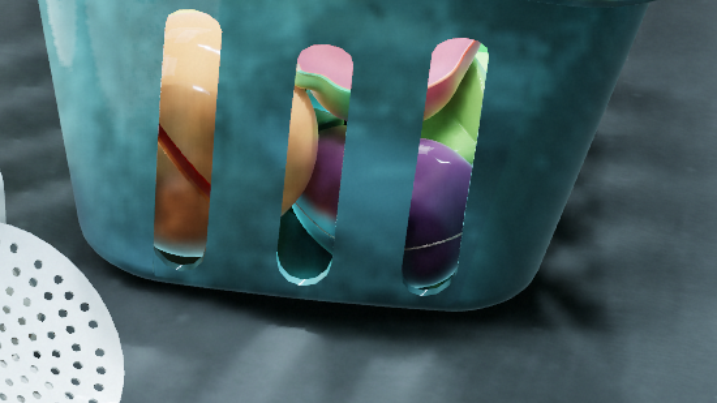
> Roughly how far is the toy skimmer located at (x=97, y=338) from the surface at (x=557, y=119) in the actual scene?
My estimate is 0.134 m.
> Tell me if the surface at (x=17, y=354) is farther away than the surface at (x=558, y=321). Write 1 for yes and 0 for no.
0
> The toy skimmer located at (x=97, y=338) — depth?
About 0.567 m from the camera.
> Is the surface at (x=386, y=56) at less than 1.3 m from the camera? Write 1 for yes and 0 for no.
1
> The surface at (x=335, y=355) is how far from the camera?
That's 0.659 m.
> Measure the surface at (x=297, y=257) to the surface at (x=176, y=218), straight line.
Around 0.045 m.
